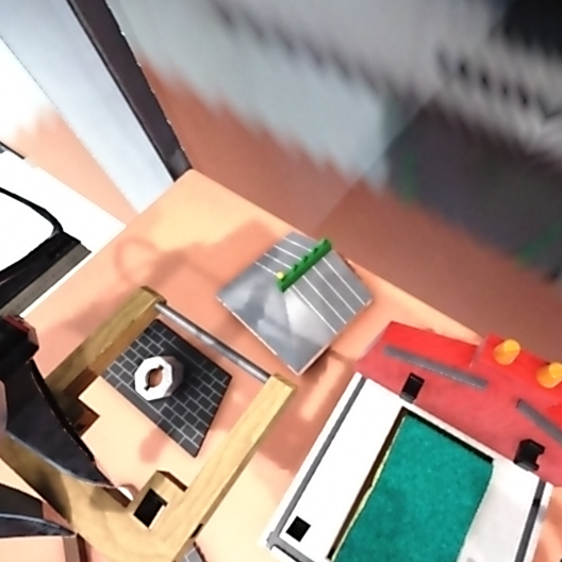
Looking at this photo, what's the depth of the spot at (353, 385)? Answer in inches.
About 11.7 in
Looking at this photo, what's the depth of the grey roof panel at (290, 307)? Answer in inches.
About 15.0 in
Looking at this photo, what's the depth of the spot at (118, 78)? Answer in inches.
About 18.5 in
Looking at this photo, what's the depth of the spot at (229, 228)? Answer in inches.
About 19.1 in
Looking at this photo, what's the depth of the spot at (284, 538)? Answer in inches.
About 10.4 in
Looking at this photo, what's the depth of the spot at (390, 506)? Answer in inches.
About 9.7 in
Tell which is farther away: the spot at (152, 297) or the spot at (187, 497).
The spot at (152, 297)
Distance, the spot at (229, 228) to the grey roof panel at (290, 307)? Answer in inches.
About 6.0 in
